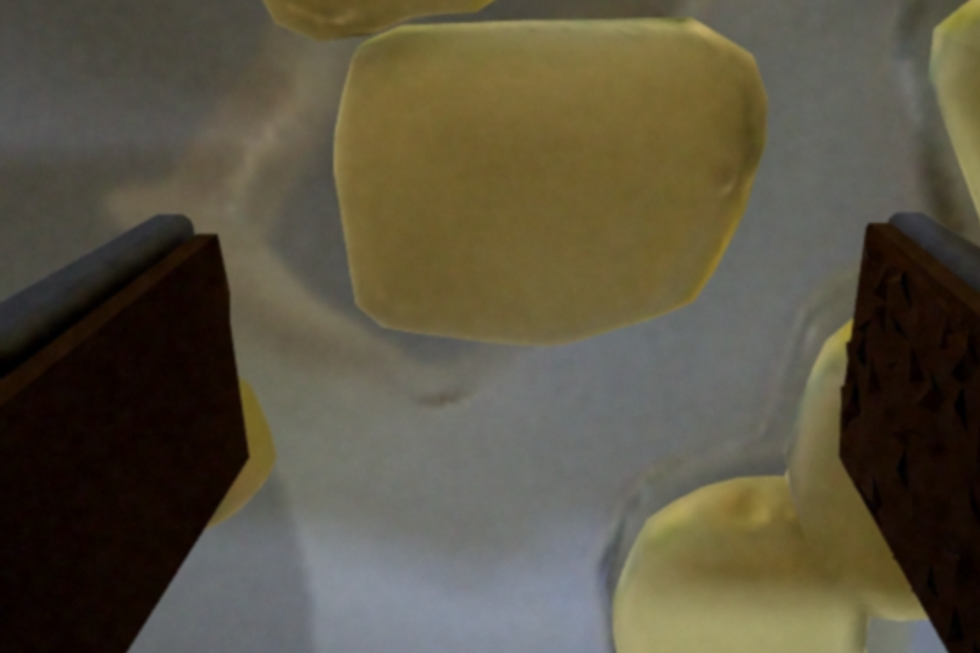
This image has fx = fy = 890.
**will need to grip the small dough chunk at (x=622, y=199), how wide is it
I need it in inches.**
1.7 inches

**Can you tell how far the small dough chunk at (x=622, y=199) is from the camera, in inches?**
3.6 inches

